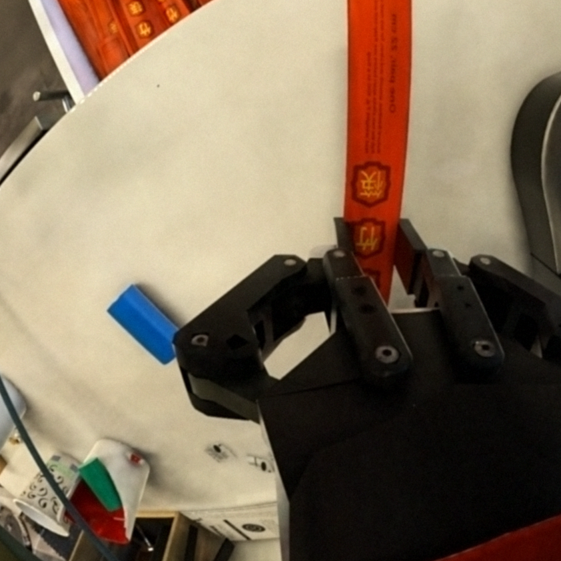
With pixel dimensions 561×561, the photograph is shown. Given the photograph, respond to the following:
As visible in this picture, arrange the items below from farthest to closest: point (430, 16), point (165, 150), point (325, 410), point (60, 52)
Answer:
point (60, 52)
point (165, 150)
point (430, 16)
point (325, 410)

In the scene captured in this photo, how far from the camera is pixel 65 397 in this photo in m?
0.346

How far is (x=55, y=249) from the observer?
25.3 cm

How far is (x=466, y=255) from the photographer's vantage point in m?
0.223

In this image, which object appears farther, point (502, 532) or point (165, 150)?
point (165, 150)

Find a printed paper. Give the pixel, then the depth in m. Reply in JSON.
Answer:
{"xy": [246, 526], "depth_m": 0.448}

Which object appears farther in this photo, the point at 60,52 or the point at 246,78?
the point at 60,52

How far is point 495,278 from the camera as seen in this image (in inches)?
4.39

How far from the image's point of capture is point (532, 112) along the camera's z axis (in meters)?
0.156

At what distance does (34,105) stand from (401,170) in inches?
56.65

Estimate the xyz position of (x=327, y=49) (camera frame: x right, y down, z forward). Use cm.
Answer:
(2.6, -13.3, 17.1)

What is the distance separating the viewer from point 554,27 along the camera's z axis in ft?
0.455

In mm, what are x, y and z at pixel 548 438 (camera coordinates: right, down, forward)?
(36, 24, 36)

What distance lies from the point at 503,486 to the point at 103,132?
0.260m

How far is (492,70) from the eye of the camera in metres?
0.163

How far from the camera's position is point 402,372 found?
0.073 metres

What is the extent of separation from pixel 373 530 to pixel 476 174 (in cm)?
22.1

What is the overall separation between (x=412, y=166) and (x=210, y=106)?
0.131 metres
